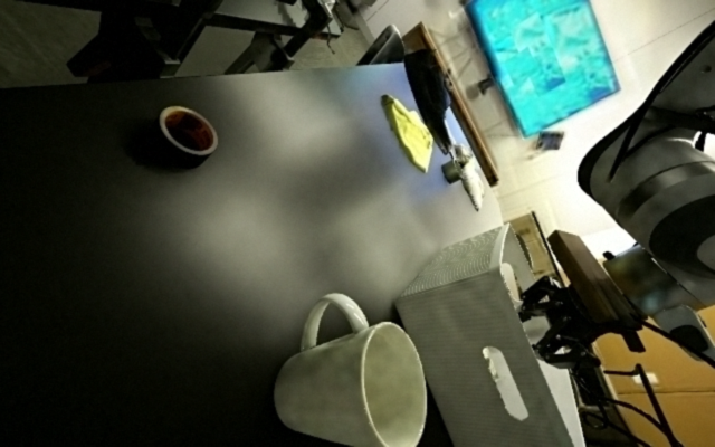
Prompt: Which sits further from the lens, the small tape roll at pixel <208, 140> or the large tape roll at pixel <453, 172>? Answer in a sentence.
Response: Of the pair the large tape roll at pixel <453, 172> and the small tape roll at pixel <208, 140>, the one farther out is the large tape roll.

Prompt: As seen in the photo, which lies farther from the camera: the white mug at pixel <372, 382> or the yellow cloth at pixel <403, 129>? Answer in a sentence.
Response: Between the yellow cloth at pixel <403, 129> and the white mug at pixel <372, 382>, the one that lies farther from the camera is the yellow cloth.

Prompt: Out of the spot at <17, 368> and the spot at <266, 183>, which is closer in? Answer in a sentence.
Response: Comparing the spot at <17, 368> with the spot at <266, 183>, the nearer to the camera is the spot at <17, 368>.

